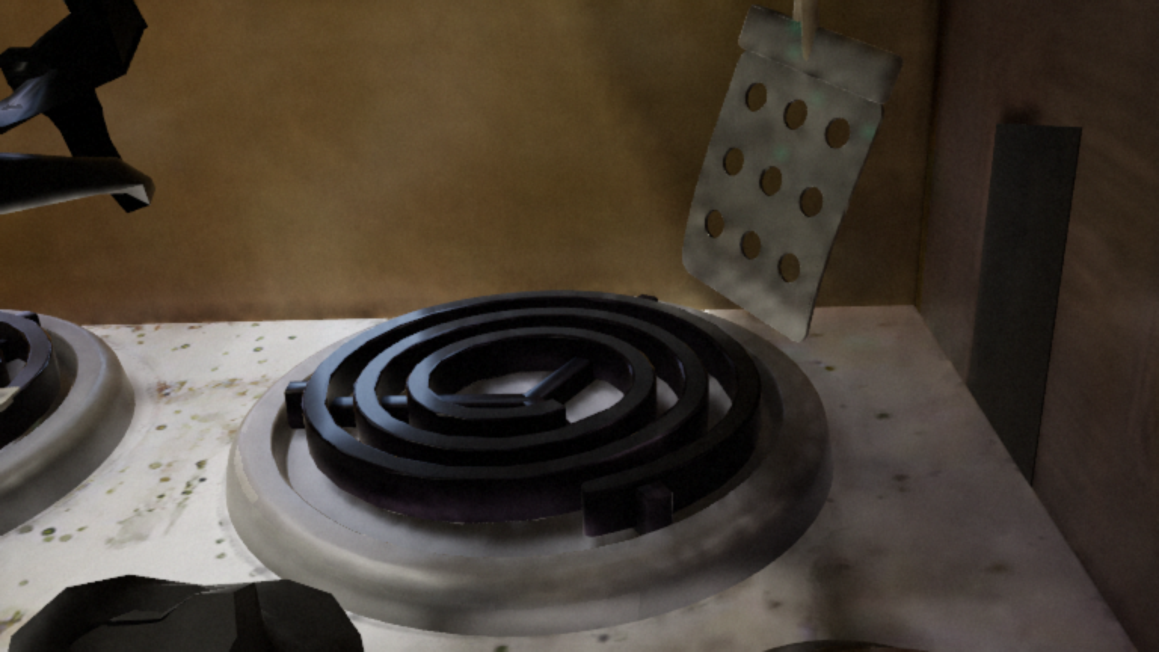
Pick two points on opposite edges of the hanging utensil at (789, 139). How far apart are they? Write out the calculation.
Physical size ≈ 4.2 cm
Edges: (732, 301), (828, 30)
Apparent size = √((828 - 732)² + (301 - 30)²) = 288 px
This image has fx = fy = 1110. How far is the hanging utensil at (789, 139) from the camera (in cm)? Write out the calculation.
Distance from the camera = focal length · physical size / apparent size = 1110 · 4.2 / 288 = 16.2 cm
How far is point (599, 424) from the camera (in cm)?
22.8
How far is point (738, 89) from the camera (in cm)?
16.4
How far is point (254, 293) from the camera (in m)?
0.328
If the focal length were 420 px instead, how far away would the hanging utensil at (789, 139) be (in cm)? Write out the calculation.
Distance from the camera = focal length · physical size / apparent size = 420 · 4.2 / 288 = 6.1 cm
